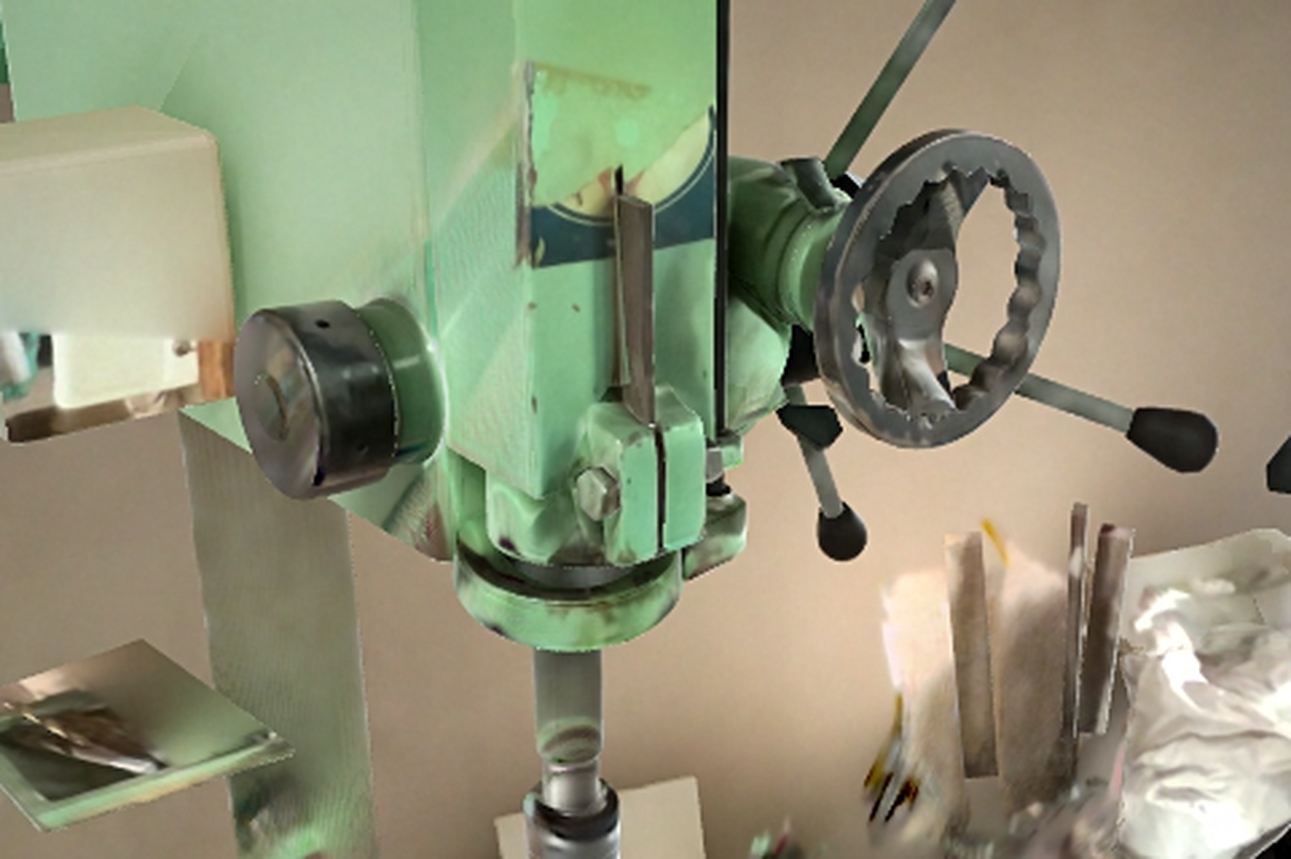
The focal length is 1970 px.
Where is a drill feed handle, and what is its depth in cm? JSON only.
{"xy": [1171, 446], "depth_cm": 95.5}
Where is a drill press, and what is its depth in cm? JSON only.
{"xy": [597, 613], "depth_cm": 85.4}
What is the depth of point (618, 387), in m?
0.82
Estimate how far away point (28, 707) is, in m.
1.15
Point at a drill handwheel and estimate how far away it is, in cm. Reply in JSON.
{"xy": [905, 245], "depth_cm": 83.2}
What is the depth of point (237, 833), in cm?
126.5
